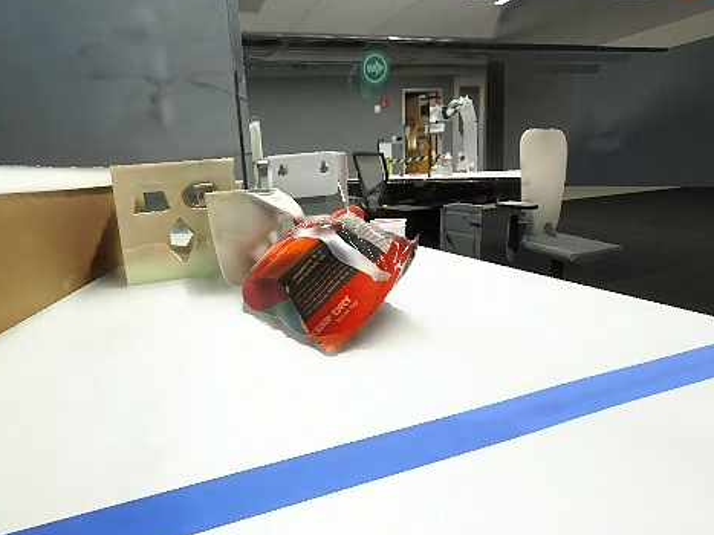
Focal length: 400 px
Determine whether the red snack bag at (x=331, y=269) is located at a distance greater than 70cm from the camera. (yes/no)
no

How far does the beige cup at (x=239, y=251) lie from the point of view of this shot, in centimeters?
40.3

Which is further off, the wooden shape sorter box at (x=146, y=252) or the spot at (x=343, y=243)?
wooden shape sorter box at (x=146, y=252)

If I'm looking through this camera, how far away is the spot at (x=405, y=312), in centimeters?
34.1

